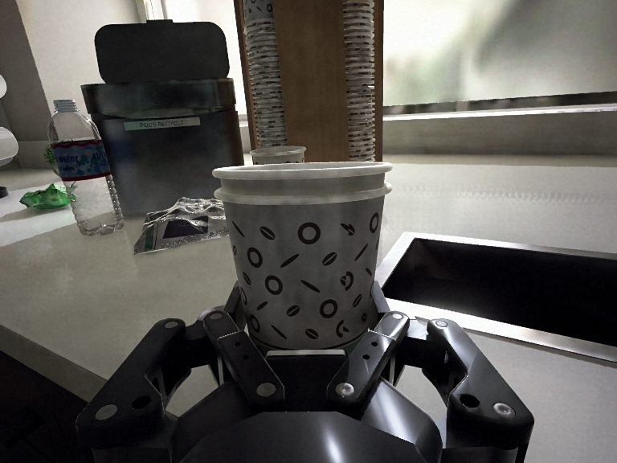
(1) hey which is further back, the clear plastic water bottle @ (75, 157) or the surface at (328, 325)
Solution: The clear plastic water bottle @ (75, 157)
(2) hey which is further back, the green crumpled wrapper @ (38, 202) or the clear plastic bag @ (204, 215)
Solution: The green crumpled wrapper
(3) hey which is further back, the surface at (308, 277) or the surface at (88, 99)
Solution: The surface at (88, 99)
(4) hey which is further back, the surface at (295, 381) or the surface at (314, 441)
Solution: The surface at (295, 381)
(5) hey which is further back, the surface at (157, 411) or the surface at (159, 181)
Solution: The surface at (159, 181)
